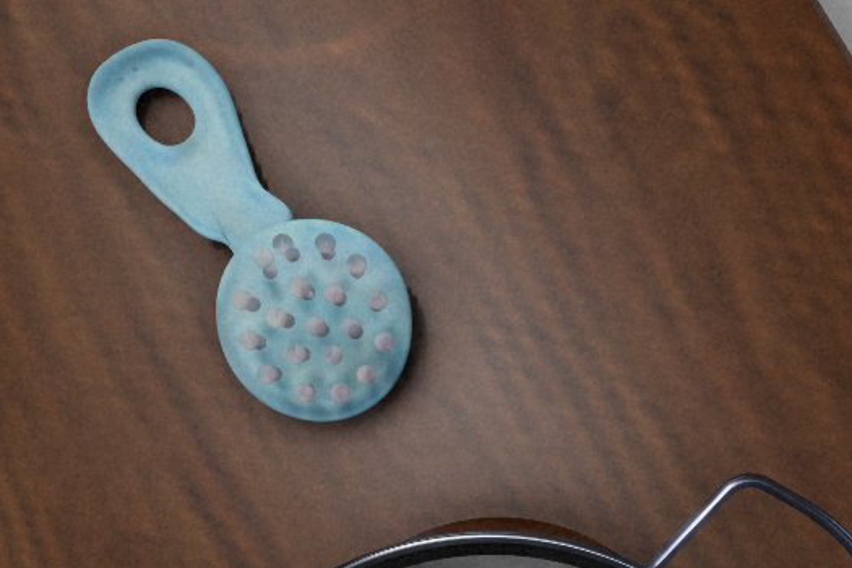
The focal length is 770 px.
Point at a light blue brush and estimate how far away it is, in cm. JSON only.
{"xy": [335, 302], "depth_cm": 15.3}
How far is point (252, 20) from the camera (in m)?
0.18
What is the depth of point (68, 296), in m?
0.18
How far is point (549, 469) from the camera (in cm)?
17.4
